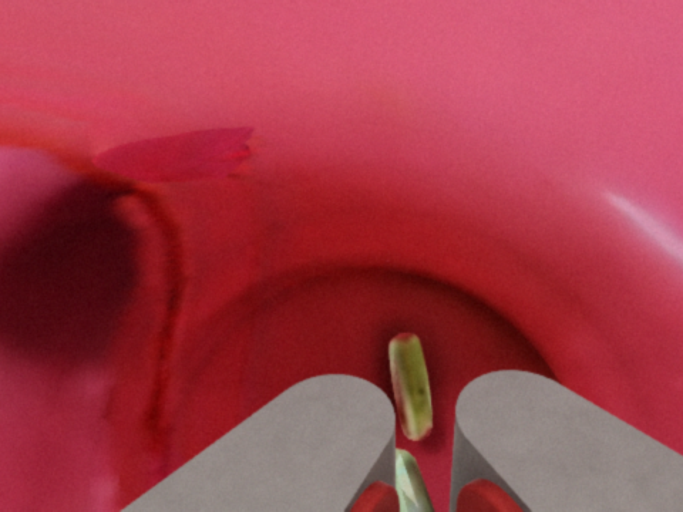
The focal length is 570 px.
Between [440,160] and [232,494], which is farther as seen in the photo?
[440,160]

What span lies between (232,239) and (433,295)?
0.188 feet

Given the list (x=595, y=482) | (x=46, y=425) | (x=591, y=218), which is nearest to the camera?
(x=595, y=482)

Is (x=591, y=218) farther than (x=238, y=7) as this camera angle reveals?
Yes

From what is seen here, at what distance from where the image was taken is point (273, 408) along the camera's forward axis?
0.284 ft

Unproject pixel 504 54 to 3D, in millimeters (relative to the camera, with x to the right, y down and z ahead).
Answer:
(27, -34, 94)

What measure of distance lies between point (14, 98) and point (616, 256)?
0.406 feet

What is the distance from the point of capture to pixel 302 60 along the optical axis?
4.16 inches

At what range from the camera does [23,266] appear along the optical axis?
12.4 centimetres

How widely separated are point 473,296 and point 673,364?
53mm

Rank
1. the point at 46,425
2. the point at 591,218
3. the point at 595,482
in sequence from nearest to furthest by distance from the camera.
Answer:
the point at 595,482, the point at 591,218, the point at 46,425

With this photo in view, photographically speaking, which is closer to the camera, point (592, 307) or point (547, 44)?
point (547, 44)

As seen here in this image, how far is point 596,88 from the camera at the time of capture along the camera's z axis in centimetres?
9.2

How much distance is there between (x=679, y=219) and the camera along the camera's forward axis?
0.11 meters

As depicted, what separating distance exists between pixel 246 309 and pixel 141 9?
9.1cm

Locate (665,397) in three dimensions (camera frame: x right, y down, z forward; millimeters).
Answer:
(84, 37, 143)

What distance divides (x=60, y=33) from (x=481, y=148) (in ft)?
0.27

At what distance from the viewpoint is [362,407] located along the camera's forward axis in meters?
0.09

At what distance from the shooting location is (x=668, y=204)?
0.347 feet

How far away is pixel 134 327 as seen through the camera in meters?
0.15

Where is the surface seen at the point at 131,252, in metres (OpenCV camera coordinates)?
(-0.051, -0.001, 0.143)

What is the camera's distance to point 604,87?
9.1 centimetres

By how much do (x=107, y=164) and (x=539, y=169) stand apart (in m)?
0.09
